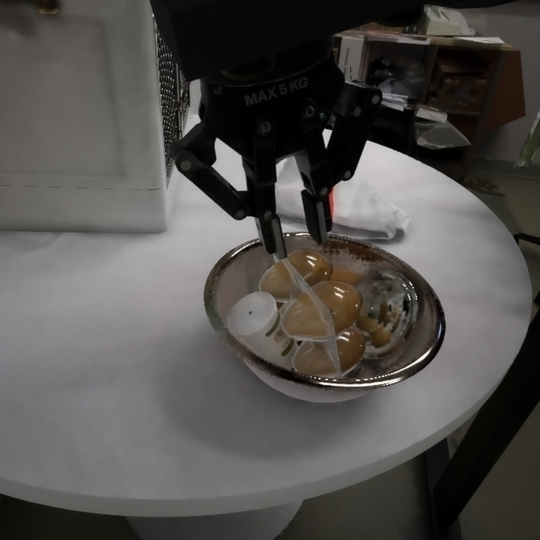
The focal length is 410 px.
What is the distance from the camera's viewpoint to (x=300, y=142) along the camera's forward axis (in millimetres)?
244

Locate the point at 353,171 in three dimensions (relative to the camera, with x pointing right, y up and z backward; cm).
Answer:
(5.4, 6.4, -26.7)

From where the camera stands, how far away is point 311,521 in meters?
0.970

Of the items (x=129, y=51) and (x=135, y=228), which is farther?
(x=135, y=228)

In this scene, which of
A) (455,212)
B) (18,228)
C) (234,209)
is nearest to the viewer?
(234,209)

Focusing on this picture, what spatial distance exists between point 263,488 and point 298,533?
0.791 meters

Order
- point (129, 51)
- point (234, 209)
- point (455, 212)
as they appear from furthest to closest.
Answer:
point (455, 212) > point (129, 51) > point (234, 209)

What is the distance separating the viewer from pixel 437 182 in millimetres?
765

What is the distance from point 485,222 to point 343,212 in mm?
242

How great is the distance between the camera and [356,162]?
26.4cm

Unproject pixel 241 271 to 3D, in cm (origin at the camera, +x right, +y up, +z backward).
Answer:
(-2.8, -0.1, -39.8)

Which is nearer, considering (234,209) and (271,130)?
(271,130)

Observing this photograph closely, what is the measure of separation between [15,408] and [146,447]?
0.371ft

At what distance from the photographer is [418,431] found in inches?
13.33

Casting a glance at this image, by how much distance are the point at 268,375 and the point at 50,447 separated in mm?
169

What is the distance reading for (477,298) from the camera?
48.6cm

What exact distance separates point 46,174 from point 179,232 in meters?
0.174

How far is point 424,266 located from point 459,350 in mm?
145

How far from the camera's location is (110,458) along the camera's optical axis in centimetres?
30.3

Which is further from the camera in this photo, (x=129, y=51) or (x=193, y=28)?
(x=129, y=51)

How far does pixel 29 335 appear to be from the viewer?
39.2cm

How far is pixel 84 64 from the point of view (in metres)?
0.428

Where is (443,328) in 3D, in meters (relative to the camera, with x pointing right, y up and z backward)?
(0.136, -0.046, -0.325)
